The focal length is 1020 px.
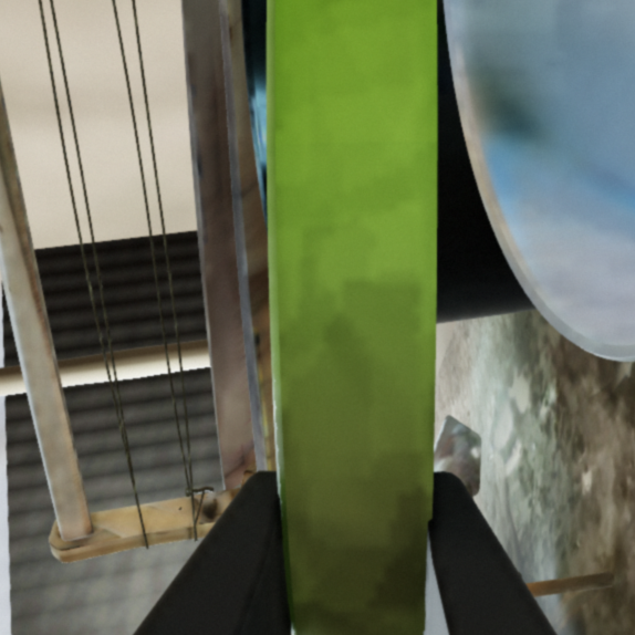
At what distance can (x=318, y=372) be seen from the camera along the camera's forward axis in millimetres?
78

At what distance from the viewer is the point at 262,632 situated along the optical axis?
76mm

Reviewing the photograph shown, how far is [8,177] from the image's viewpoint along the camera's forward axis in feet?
1.940

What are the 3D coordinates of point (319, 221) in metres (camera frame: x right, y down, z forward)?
(0.000, -0.007, 0.076)

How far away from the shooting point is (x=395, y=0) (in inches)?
2.93

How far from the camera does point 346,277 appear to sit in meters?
0.076

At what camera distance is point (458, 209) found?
315 millimetres

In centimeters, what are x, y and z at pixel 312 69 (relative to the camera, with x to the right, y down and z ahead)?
(0.0, -1.8, 7.5)

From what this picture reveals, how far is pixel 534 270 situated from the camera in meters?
0.198

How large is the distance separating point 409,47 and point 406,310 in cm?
1.9

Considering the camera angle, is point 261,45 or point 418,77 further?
point 261,45

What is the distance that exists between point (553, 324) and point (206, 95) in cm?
49.2

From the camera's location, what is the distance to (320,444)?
0.264ft

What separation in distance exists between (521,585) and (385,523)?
15 millimetres

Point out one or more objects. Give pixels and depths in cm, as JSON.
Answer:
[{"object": "lime green lid", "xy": [333, 121], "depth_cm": 7.5}]

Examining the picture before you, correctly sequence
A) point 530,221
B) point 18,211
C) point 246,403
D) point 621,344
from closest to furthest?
point 621,344 < point 530,221 < point 18,211 < point 246,403

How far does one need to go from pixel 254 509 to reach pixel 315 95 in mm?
34

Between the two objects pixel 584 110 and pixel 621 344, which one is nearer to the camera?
pixel 621 344
